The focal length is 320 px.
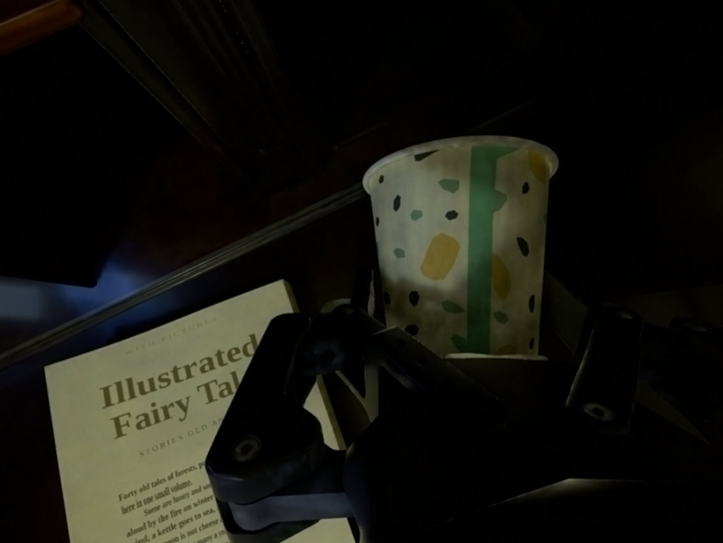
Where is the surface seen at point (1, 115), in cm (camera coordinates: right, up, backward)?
(-21.1, 9.3, -19.5)

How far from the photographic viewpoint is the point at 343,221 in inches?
7.92

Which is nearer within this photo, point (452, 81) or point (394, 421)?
point (394, 421)

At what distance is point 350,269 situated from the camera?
0.196 m

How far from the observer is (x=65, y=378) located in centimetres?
17.0

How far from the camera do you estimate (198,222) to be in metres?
0.206

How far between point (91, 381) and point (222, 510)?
146 mm

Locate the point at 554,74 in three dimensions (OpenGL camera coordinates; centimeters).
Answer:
(11.1, 11.3, -17.7)

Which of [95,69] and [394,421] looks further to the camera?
[95,69]

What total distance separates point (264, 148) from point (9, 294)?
0.195 m

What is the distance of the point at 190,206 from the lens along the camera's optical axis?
208mm

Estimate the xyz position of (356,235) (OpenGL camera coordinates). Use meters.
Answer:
(-0.003, 0.023, -0.199)

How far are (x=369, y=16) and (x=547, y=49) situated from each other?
11.7 cm

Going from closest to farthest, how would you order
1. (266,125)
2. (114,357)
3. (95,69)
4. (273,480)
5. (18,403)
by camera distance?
(273,480), (266,125), (114,357), (18,403), (95,69)

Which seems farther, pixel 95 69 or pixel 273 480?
pixel 95 69

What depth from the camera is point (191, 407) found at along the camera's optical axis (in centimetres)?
16.8

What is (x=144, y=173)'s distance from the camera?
0.216 m

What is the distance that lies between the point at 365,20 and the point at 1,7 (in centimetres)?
19.7

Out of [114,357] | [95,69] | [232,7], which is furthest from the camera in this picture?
[95,69]

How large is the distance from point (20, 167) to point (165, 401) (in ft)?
0.523

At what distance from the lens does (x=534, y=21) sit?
199mm

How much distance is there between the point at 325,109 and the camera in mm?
206

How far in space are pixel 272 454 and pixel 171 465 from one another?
13.3 centimetres
